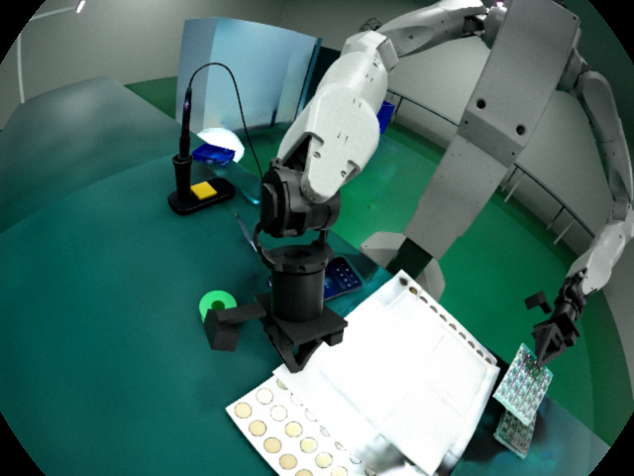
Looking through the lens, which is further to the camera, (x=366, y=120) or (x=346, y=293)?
(x=346, y=293)

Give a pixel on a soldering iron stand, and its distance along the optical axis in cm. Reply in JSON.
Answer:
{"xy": [188, 202], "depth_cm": 47.4}

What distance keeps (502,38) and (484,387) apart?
0.762 metres

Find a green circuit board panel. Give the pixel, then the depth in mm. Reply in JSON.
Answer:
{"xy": [523, 371], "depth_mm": 285}

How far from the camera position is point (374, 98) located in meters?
0.300

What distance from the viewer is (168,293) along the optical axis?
33.9cm

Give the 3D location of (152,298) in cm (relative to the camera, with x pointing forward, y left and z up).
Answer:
(32.1, 25.7, -9.5)

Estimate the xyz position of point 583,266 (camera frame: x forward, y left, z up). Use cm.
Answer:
(32.9, -61.0, -6.5)

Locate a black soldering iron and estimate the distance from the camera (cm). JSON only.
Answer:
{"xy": [185, 146], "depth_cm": 39.4}

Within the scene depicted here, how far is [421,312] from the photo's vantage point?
16.79 inches

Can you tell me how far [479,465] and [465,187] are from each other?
0.683 m

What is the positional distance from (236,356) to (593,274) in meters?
0.741

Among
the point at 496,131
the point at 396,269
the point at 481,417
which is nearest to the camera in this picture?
the point at 481,417

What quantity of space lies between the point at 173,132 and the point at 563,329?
1.207m

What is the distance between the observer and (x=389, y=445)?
241mm

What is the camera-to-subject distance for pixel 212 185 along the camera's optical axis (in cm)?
53.5

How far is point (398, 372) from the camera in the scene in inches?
12.95

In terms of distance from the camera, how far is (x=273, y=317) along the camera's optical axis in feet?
0.822

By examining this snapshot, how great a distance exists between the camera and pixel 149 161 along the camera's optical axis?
1.863 feet

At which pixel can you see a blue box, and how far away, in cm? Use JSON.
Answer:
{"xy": [206, 150], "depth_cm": 67.1}

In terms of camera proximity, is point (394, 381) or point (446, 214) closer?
point (394, 381)

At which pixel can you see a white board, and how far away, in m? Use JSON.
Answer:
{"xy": [281, 431], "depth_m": 0.235}
